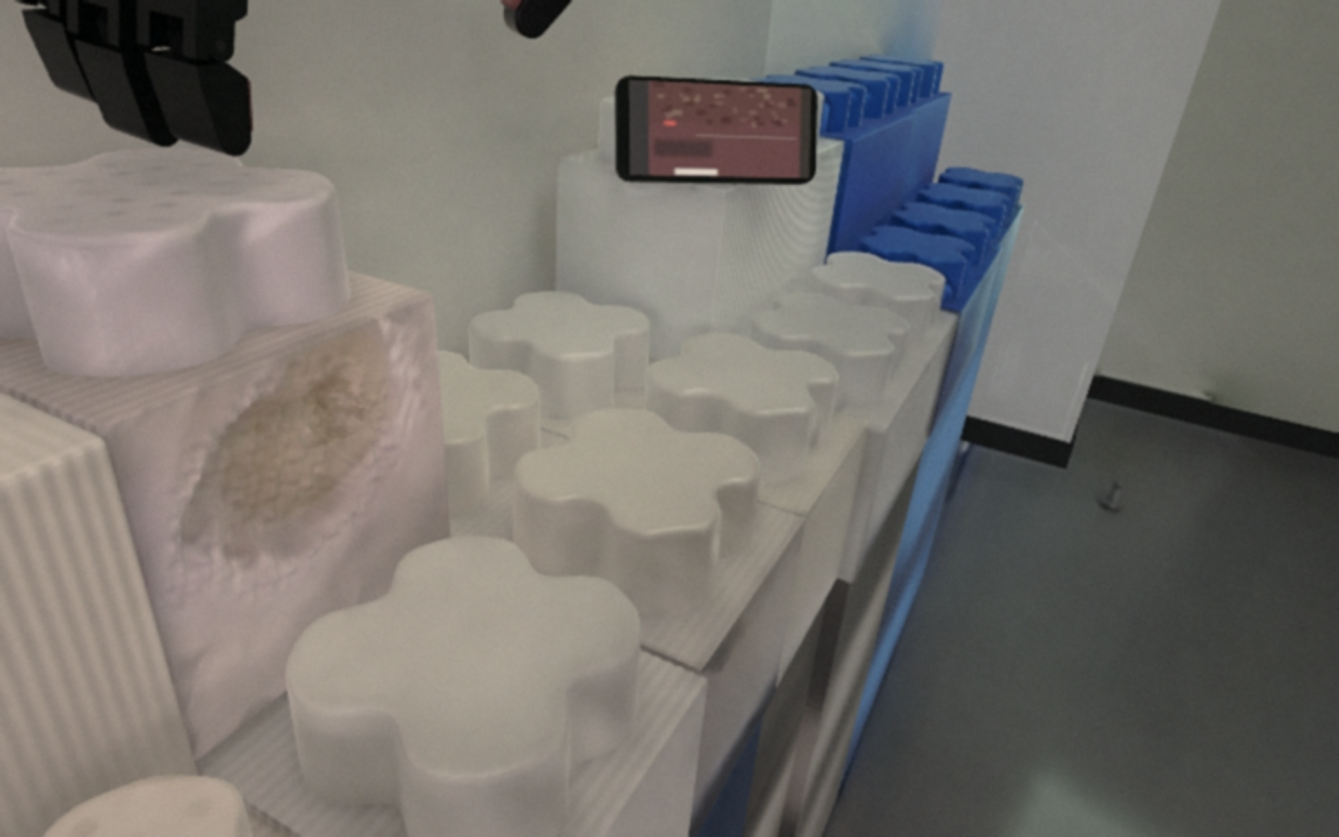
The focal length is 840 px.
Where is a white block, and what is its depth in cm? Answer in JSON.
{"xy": [865, 313], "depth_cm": 71.6}
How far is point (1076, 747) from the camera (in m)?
1.340
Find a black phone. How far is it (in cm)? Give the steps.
Position in the image: (750, 142)
Opposite edges: (615, 128), (817, 132)
Size in pixels = √((817 − 615)² + (132 − 128)²) = 202 px
True size ≈ 15.6 cm
Depth = focal length × true size / size in pixels = 840 × 15.6 / 202 = 64.9 cm
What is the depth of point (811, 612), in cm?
63.6
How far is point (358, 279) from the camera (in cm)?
38.1
